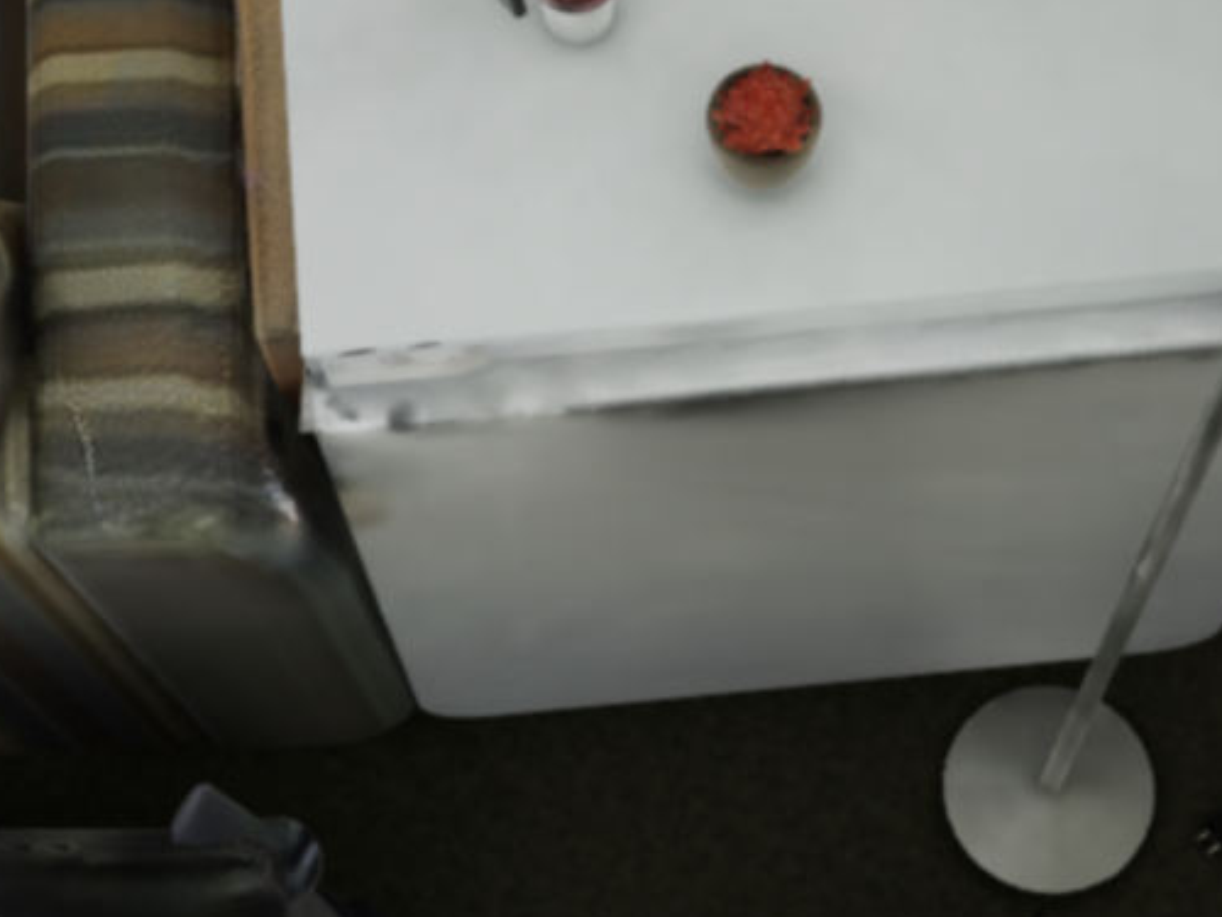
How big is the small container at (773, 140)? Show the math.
Real span ≈ 6.6 cm
Opposite edges: (745, 66), (784, 183)
Apparent span = sqrt((784 - 745)^2 + (183 - 66)^2) = 123 px
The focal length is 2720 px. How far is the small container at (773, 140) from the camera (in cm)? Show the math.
Depth = focal length * real span / apparent span = 2720 * 6.6 / 123 = 146.0 cm
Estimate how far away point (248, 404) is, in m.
1.539
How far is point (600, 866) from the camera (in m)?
2.066
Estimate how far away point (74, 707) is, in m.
1.891
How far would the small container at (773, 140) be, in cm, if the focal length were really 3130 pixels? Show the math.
Depth = focal length * real span / apparent span = 3130 * 6.6 / 123 = 168.0 cm
